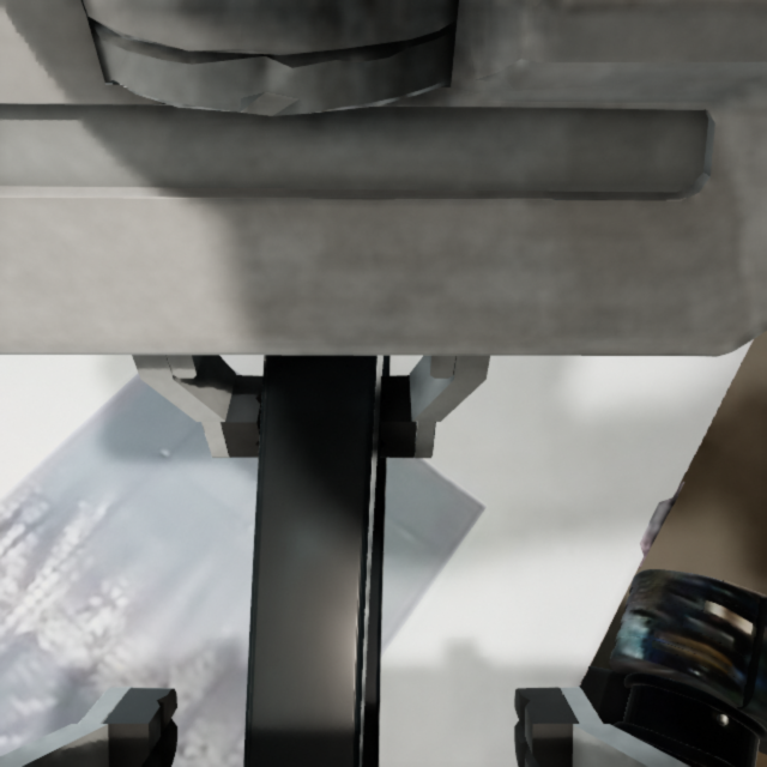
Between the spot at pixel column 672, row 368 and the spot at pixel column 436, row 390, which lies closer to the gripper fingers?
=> spot at pixel column 436, row 390
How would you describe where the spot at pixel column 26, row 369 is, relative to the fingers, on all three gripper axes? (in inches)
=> left by 7.0, up by 3.1 and forward by 7.3
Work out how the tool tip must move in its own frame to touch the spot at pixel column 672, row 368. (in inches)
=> right by 6.4, up by 3.1 and forward by 7.4
